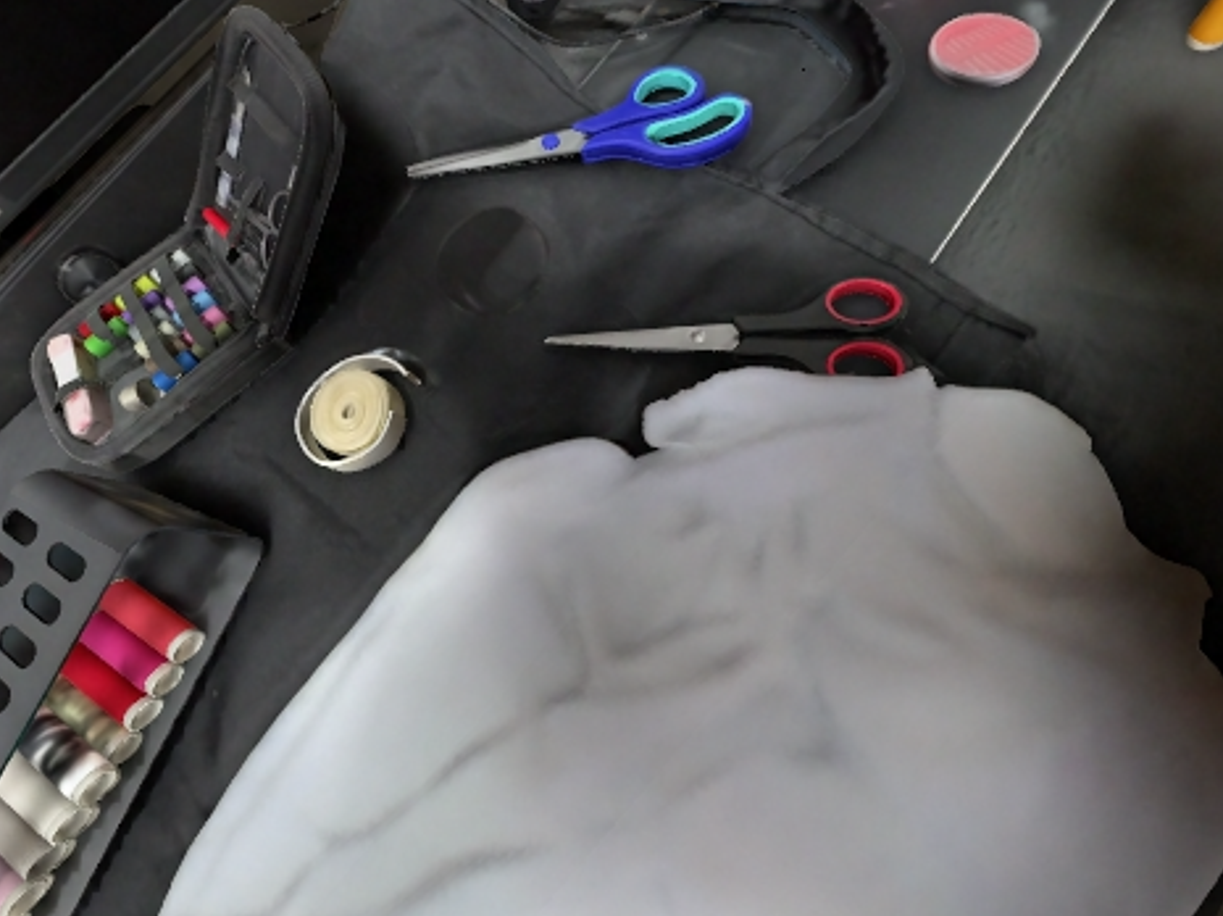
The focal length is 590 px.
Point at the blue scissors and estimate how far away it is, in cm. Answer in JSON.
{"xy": [637, 127], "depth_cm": 34.8}
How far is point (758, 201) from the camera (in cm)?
32.9
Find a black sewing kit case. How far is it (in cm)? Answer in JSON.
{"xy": [274, 114], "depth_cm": 31.0}
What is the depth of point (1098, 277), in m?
0.284
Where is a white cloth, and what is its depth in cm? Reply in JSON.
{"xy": [756, 801], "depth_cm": 20.6}
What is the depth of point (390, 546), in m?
0.307
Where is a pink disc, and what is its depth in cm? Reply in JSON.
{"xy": [966, 61], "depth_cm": 33.0}
